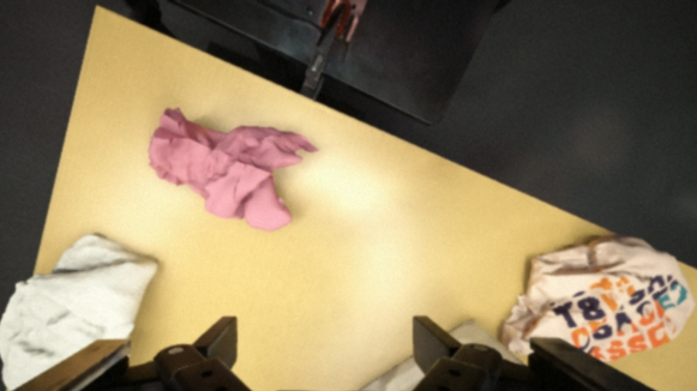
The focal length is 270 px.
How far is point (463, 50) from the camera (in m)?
0.36
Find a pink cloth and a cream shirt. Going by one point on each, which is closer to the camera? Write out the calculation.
Pink cloth: pixel (187, 155), depth ≈ 31.7 cm
Cream shirt: pixel (588, 308), depth ≈ 39.0 cm
Comparison: 31.7 < 39.0
Closer to the camera: pink cloth
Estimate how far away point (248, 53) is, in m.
1.01
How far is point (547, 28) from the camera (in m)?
1.06
